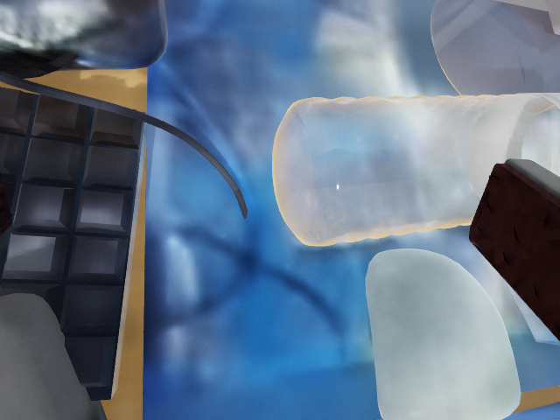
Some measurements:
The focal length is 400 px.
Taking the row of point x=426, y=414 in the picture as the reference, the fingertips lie above it.
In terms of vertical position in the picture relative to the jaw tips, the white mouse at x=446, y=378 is further down.
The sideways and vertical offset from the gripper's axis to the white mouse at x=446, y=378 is 6.6 centimeters right and 9.0 centimeters down.
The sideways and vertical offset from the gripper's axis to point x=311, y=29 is 3.2 centimeters right and 1.2 centimeters up.
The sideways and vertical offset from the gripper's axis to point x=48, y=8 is 7.0 centimeters left and 2.6 centimeters up.
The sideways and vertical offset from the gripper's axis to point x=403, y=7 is 9.3 centimeters right and 2.1 centimeters up.
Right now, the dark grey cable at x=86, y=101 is 10.4 centimeters from the gripper tips.
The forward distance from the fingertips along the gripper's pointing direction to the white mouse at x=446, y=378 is 2.6 centimeters.
